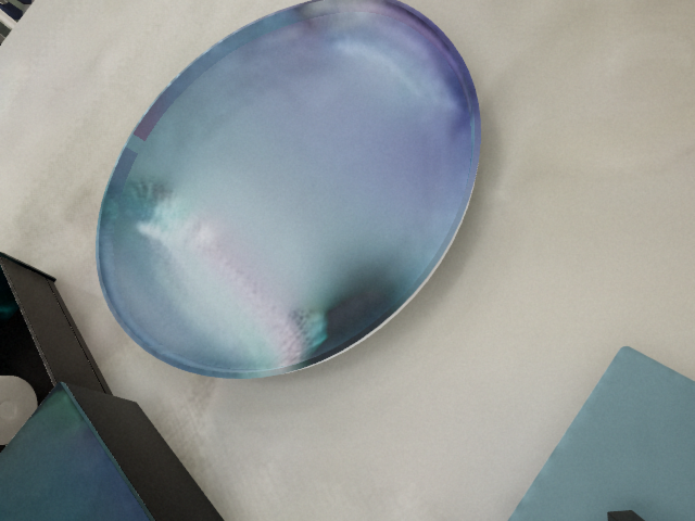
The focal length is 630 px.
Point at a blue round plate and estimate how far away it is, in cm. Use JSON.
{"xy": [240, 185], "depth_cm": 40.6}
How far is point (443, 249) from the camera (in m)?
0.293
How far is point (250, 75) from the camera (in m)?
0.438
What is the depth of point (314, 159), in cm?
38.6
